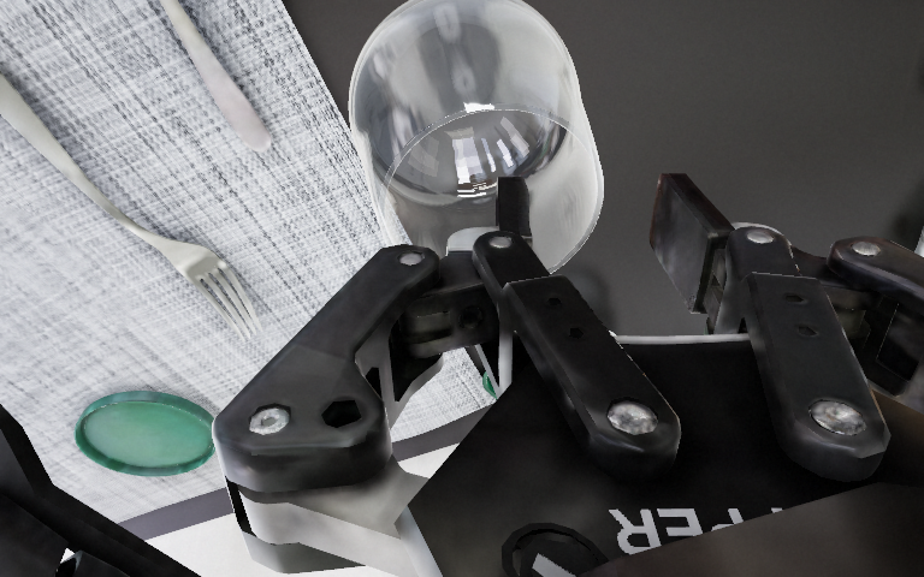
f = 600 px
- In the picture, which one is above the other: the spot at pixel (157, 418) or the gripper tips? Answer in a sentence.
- In the picture, the gripper tips are above the spot at pixel (157, 418).
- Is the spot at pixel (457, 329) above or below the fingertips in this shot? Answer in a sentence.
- The spot at pixel (457, 329) appears below the fingertips in the shot.
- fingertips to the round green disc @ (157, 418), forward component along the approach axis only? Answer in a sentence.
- The approach depth from the fingertips to the round green disc @ (157, 418) is about 13.1 centimeters.
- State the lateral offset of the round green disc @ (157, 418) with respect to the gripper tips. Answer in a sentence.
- Seen from the wrist camera, the round green disc @ (157, 418) is offset from the fingertips by 23.5 centimeters to the left.
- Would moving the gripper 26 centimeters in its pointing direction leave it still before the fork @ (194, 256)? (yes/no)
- no
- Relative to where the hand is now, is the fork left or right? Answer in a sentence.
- Compared with the jaws, the fork is off to the left.
